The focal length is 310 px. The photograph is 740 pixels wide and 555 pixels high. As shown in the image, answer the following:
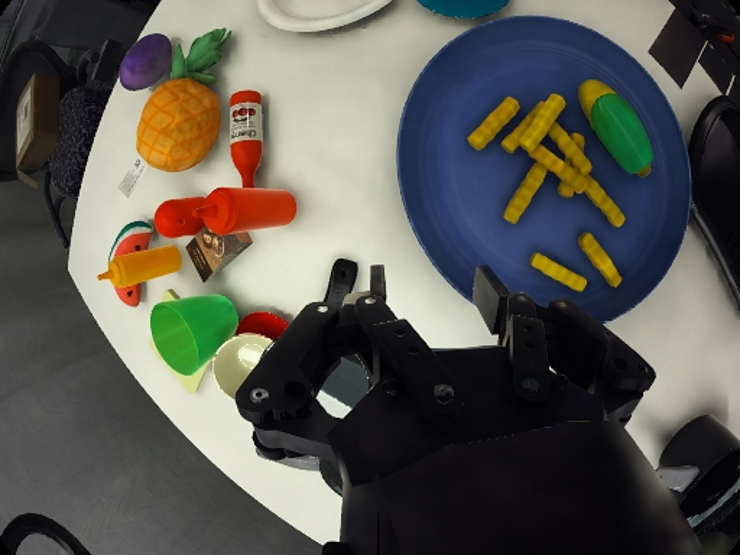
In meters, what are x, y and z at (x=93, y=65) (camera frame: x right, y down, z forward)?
(-0.973, -0.744, 0.598)

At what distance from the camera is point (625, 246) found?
0.660ft

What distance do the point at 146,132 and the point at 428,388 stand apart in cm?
32.4

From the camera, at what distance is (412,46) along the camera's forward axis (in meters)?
0.221

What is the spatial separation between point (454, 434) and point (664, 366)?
1.062 feet

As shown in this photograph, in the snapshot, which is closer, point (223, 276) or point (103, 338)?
point (223, 276)

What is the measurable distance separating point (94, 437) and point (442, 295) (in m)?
0.776

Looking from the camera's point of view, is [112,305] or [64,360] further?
[64,360]

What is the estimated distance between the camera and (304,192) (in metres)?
0.277

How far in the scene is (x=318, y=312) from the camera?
117 millimetres

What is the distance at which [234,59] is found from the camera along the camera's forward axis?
265 millimetres

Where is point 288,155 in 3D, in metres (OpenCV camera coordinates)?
(-0.077, -0.116, 0.273)

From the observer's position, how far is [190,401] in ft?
1.312

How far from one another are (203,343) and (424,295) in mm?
208

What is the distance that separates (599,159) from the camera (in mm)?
193

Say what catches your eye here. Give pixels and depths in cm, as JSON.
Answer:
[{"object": "orange mustard bottle", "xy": [143, 262], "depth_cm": 28.1}, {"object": "red ketchup bottle", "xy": [262, 214], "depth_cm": 22.9}, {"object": "green cup", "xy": [203, 328], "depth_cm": 26.1}, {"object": "small printed box", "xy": [208, 253], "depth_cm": 29.9}, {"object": "toy pineapple", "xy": [165, 145], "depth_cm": 23.5}]

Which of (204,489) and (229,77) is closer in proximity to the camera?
(229,77)

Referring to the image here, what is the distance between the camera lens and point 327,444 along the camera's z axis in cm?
7.3
